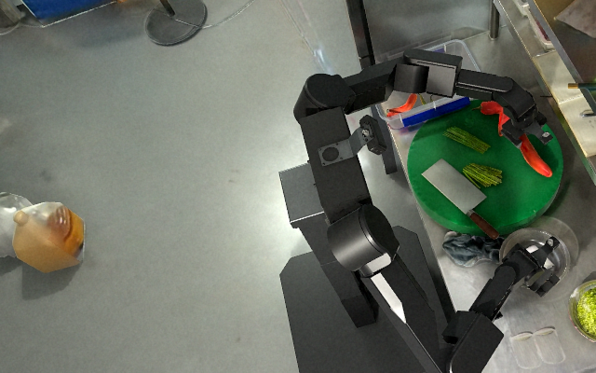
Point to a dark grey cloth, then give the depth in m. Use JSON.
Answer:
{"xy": [480, 245], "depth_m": 1.768}

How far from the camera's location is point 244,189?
10.020 feet

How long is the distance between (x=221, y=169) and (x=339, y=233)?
1939 mm

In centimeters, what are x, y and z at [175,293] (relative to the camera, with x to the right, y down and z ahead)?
(-59.9, 52.1, 286.8)

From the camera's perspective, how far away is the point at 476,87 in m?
1.63

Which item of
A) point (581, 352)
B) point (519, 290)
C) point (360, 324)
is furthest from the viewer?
point (360, 324)

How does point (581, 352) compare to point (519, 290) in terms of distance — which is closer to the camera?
point (581, 352)

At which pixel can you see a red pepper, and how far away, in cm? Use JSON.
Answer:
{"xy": [532, 157], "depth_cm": 176.4}

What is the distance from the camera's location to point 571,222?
1760 millimetres

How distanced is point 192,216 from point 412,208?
112.7 cm

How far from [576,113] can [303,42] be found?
80.13 inches

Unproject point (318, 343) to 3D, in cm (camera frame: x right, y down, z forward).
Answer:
(8.3, 62.2, 232.5)

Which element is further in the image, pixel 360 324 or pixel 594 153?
pixel 360 324

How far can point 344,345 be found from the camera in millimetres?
2297

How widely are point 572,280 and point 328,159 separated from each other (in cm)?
84.4

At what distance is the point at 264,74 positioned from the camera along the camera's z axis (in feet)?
11.15

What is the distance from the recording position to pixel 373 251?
126.5 cm

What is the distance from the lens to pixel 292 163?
3.06m

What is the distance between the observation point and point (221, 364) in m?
2.64

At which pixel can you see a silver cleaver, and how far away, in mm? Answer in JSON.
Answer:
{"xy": [466, 197], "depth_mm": 1795}
